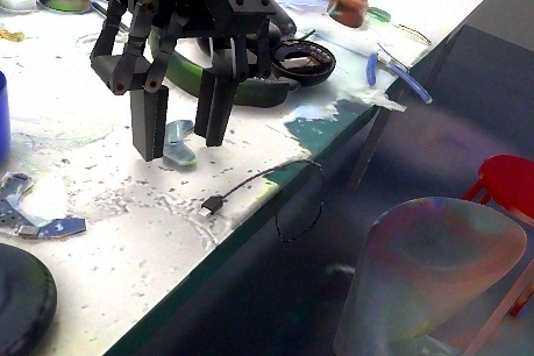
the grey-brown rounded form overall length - 449 mm
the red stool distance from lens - 1079 mm
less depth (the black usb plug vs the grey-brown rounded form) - the black usb plug
